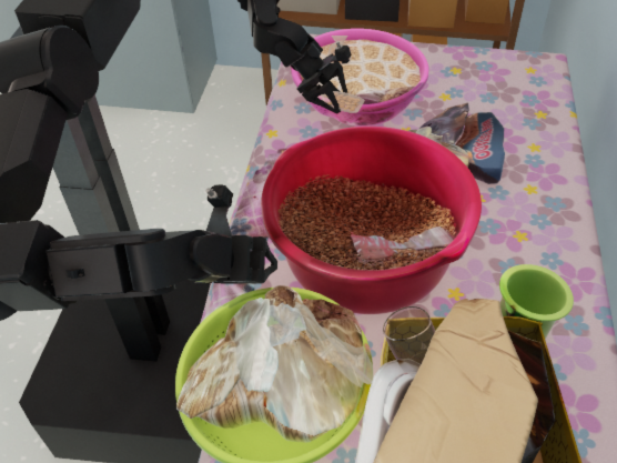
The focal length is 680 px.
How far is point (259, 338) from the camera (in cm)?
106.5
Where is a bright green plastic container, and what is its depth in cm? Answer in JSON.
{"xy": [540, 299], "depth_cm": 125.5}
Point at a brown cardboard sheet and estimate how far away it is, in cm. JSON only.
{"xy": [434, 460], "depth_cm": 90.0}
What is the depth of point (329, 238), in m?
1.31
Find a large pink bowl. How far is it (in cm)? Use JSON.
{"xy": [412, 168], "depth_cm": 145.0}
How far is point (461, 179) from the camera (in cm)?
133.9
